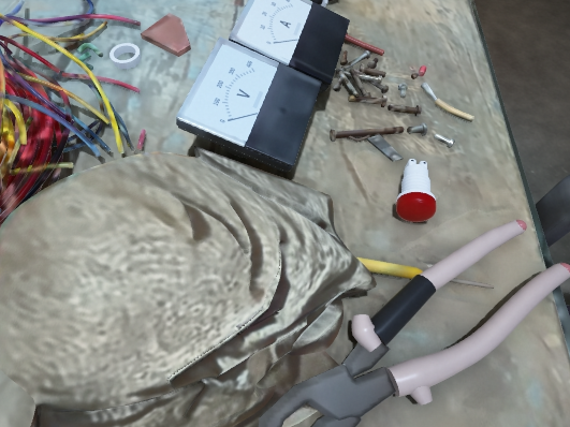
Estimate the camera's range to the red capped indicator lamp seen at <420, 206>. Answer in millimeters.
268 millimetres
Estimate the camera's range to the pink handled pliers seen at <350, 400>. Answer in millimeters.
215 millimetres
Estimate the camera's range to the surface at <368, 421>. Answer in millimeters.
223 millimetres
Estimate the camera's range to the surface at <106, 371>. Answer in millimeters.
181 millimetres
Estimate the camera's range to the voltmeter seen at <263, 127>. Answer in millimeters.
269 millimetres
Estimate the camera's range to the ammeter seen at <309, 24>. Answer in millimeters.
321 millimetres
